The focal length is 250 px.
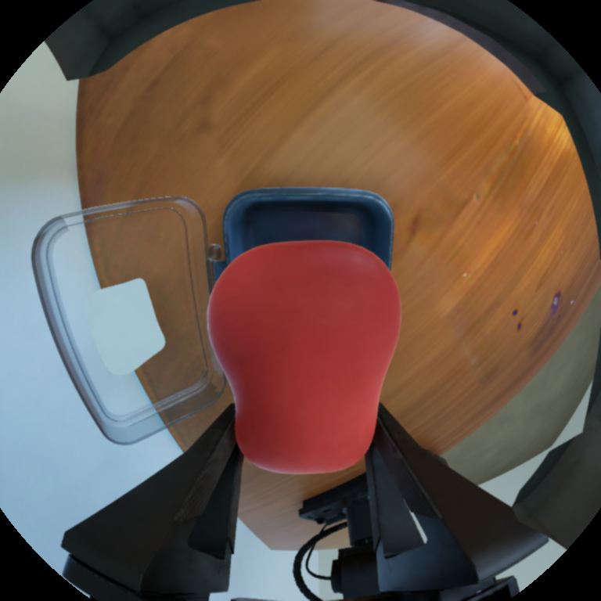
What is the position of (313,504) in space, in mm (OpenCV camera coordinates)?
(17, 265, 252)

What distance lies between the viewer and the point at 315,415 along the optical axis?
0.208 ft

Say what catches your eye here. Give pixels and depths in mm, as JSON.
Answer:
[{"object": "red soap bar", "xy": [278, 334], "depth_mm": 53}]

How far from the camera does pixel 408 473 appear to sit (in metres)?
0.049

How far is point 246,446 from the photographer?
7.3cm

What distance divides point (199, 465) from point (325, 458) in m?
0.040

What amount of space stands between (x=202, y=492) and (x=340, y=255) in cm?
6.5

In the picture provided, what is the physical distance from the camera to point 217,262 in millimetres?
121

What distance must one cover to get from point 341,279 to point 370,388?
32 mm

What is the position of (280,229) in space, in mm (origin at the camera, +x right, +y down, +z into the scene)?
(-11, -39, 135)

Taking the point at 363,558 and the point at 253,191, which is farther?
the point at 363,558

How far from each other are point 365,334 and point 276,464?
0.057 metres

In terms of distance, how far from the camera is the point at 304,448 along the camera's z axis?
0.068m

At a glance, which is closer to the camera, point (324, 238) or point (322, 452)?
point (322, 452)

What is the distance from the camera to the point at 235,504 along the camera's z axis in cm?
6.9

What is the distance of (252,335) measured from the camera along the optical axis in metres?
0.053

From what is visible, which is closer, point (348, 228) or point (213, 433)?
point (213, 433)

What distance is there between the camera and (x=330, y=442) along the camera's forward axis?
0.223 ft
